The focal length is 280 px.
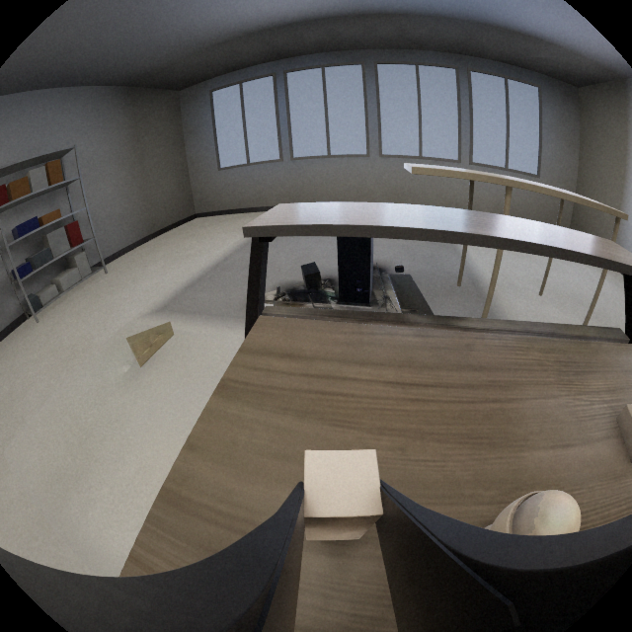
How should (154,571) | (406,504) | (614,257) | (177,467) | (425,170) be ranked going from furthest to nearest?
(425,170) → (614,257) → (177,467) → (154,571) → (406,504)

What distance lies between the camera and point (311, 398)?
253 millimetres

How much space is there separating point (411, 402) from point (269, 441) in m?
0.132

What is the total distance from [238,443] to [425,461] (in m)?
0.154

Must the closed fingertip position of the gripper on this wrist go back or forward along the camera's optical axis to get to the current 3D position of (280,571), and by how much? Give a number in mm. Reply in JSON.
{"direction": "back", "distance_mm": 66}

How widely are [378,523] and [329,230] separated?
10.60 inches

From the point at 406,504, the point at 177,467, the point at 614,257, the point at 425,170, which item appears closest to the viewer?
the point at 406,504

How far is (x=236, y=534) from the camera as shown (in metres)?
0.144

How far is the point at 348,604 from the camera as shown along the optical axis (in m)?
0.100

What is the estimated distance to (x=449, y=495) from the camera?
6.16 inches

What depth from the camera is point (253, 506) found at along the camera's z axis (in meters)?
0.164

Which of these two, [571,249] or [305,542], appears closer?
[305,542]

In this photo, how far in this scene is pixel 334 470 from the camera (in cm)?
9.6

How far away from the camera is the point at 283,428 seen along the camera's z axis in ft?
0.739

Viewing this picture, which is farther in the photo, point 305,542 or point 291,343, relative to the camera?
point 291,343

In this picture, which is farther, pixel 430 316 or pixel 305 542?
pixel 430 316

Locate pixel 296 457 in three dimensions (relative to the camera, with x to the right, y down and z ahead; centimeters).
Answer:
(-1.5, 11.2, 20.0)

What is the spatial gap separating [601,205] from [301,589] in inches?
68.59

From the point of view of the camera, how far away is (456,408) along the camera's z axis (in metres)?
0.224

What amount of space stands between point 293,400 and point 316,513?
172 mm

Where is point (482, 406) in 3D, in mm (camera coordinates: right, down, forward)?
(158, 86, 220)

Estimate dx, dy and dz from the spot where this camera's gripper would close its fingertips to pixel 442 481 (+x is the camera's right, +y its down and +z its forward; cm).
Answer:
(8.7, 5.2, 6.5)

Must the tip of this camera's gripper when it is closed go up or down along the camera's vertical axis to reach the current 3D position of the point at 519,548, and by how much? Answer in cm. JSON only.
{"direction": "up", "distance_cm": 3.2}

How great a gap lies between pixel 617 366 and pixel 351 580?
1.372ft

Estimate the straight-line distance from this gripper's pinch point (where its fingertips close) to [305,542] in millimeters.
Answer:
87

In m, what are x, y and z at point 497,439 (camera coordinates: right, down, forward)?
(0.157, 0.107, 0.187)

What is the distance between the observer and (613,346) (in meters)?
0.245
